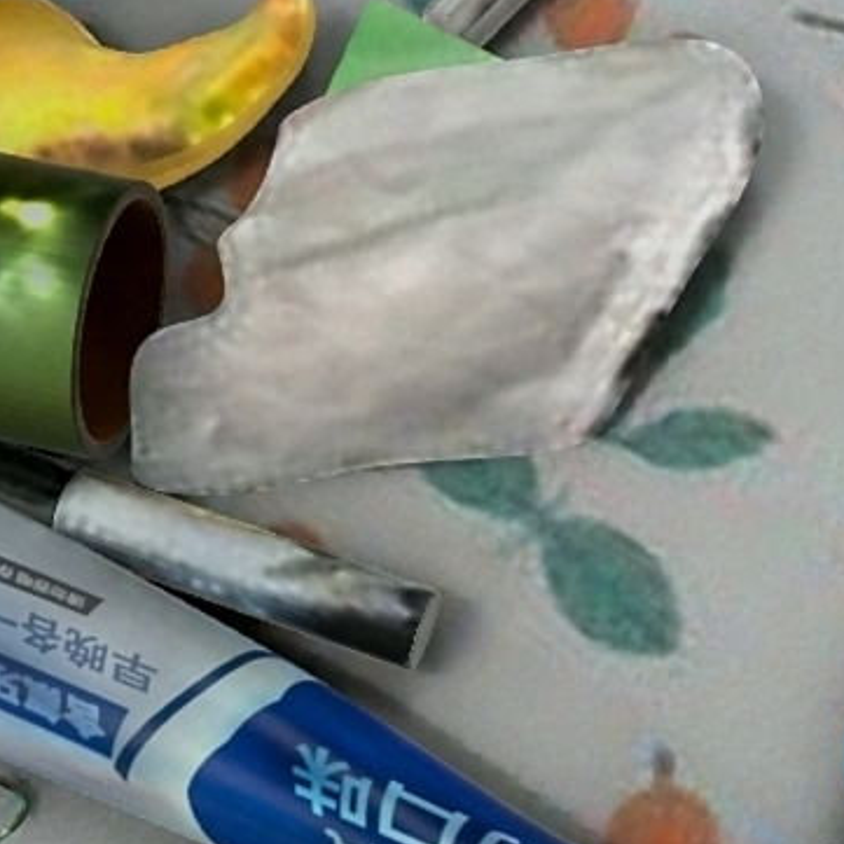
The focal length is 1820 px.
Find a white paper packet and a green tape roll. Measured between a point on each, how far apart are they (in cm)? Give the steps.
White paper packet: pixel (386, 281), depth ≈ 37.3 cm
Green tape roll: pixel (31, 300), depth ≈ 33.7 cm
Offset across the image ≈ 6.3 cm
Depth offset = 37.3 - 33.7 = 3.6 cm
Total distance = √(offset across the image² + depth offset²) = √(6.3² + 3.6²) = 7.3 cm
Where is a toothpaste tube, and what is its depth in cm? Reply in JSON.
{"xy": [305, 777], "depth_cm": 34.2}
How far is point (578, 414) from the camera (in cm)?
38.3
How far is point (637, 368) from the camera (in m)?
0.383
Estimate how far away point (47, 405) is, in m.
0.345
